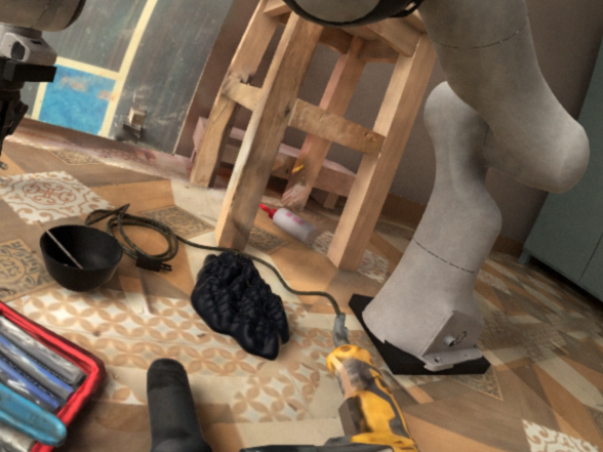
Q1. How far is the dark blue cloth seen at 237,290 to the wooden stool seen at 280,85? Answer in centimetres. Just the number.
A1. 31.4

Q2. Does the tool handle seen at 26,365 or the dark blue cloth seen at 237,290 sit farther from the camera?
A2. dark blue cloth

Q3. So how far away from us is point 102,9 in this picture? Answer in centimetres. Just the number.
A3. 59.3

